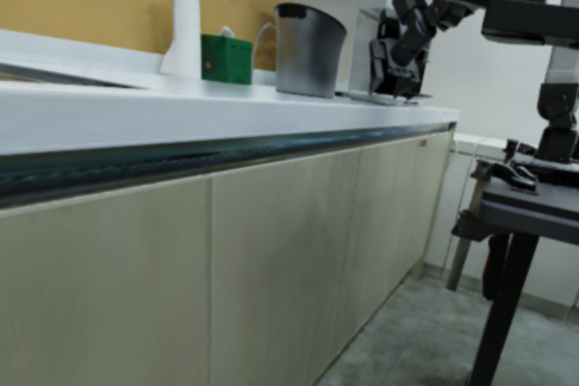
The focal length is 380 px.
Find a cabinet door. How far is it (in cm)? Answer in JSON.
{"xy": [281, 330], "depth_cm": 78.1}
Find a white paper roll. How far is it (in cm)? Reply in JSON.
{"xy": [186, 7], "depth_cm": 93.3}
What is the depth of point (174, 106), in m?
0.393
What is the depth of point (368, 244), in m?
1.128
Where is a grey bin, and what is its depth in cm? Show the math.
Location: (313, 76)
Edge pixels: (276, 48), (339, 56)
Span in pixels = sqrt((339 - 276)^2 + (56 - 48)^2) = 64 px
Actual span ≈ 14.7 cm
Depth = focal length * actual span / span in pixels = 380 * 14.7 / 64 = 87.3 cm
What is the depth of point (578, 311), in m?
1.765
